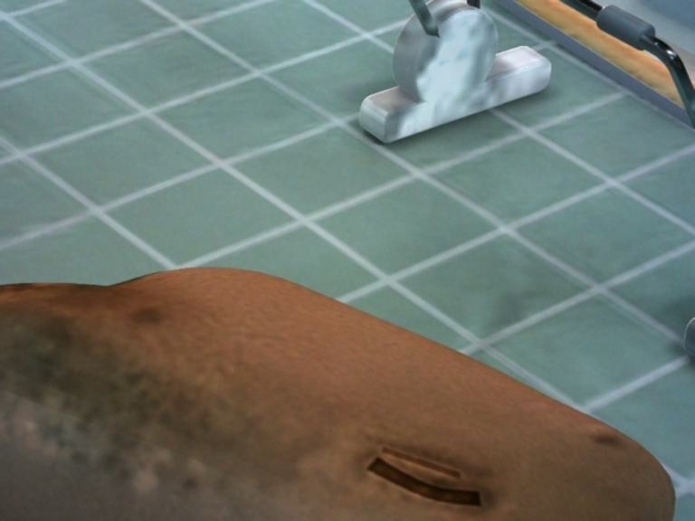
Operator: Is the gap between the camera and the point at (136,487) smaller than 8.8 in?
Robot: no
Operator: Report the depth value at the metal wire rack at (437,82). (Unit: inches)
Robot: 29.6
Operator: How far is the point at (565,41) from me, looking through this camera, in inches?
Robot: 32.0
